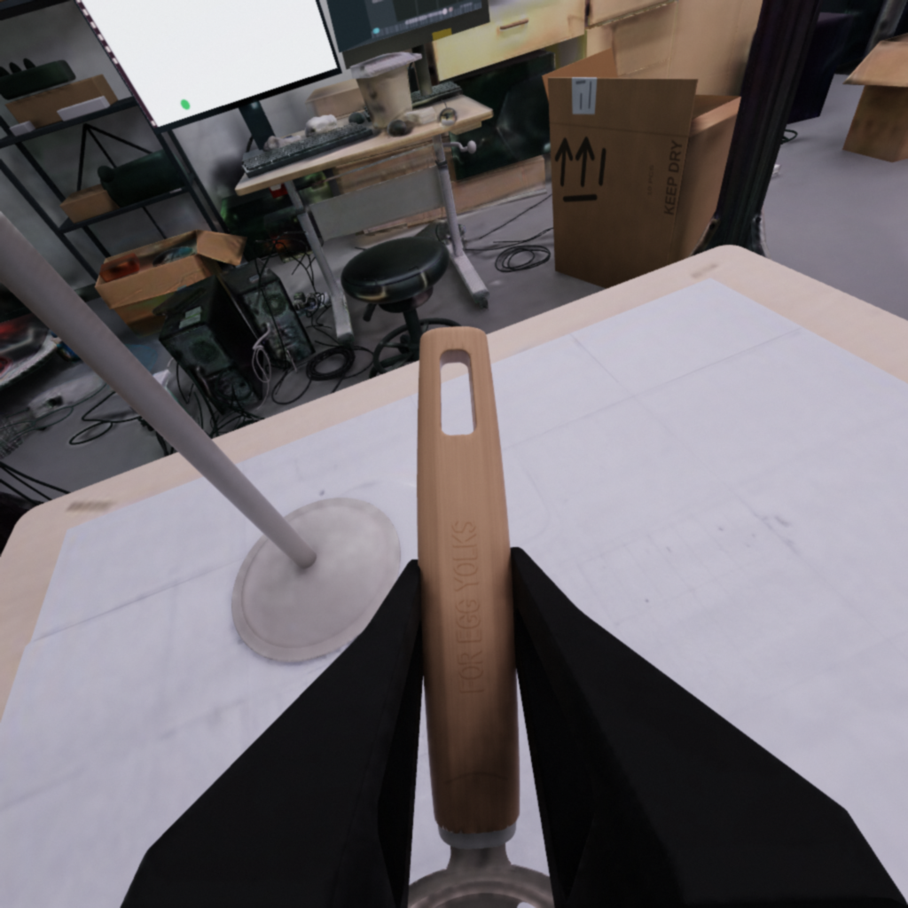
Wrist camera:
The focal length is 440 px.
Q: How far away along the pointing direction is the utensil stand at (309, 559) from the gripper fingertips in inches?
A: 6.9 inches
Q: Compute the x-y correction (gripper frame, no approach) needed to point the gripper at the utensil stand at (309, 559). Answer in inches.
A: 4.5 inches to the left, then 6.3 inches down
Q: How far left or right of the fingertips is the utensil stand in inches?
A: 4.5 inches to the left
